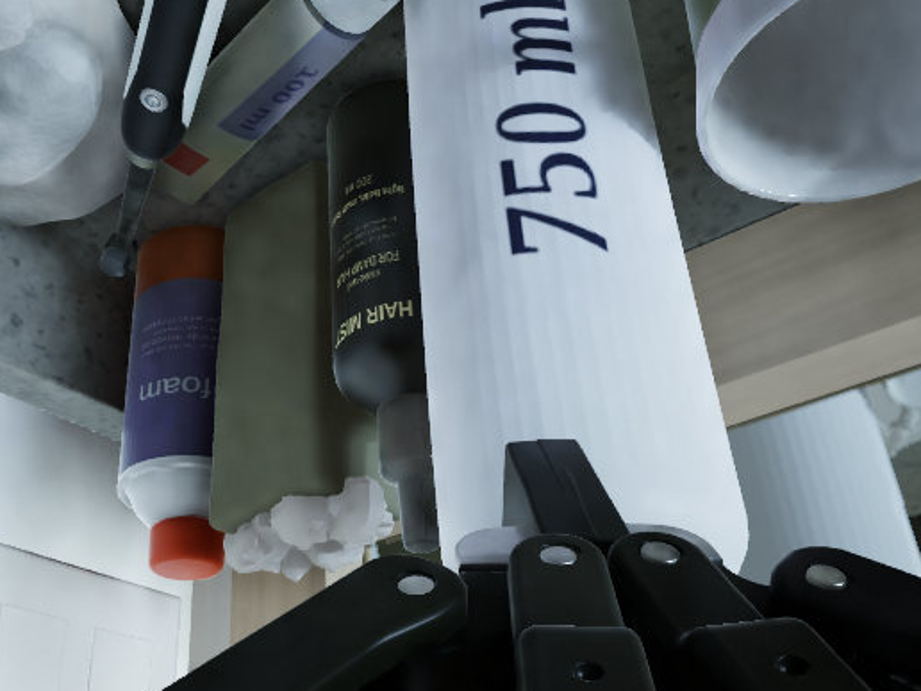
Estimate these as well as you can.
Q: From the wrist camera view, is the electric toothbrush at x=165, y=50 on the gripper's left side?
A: yes
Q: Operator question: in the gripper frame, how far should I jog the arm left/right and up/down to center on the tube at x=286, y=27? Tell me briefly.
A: Shift 4.8 centimeters left and 7.1 centimeters up.
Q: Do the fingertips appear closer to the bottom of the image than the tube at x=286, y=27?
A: Yes.
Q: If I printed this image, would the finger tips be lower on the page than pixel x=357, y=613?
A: No.
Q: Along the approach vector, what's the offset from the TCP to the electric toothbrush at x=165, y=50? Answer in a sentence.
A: The along-axis distance from the fingertips to the electric toothbrush at x=165, y=50 works out to 21.2 centimeters.
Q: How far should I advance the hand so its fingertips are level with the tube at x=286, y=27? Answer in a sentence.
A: In the pointing direction, the distance still to close between the jaws and the tube at x=286, y=27 is 20.8 centimeters.
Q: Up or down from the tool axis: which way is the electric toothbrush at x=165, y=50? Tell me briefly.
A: You'd move up.
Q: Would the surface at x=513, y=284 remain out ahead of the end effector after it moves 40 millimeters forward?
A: yes
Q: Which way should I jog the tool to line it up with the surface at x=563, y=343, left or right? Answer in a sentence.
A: To line up with the surface at x=563, y=343, the gripper must shift right.
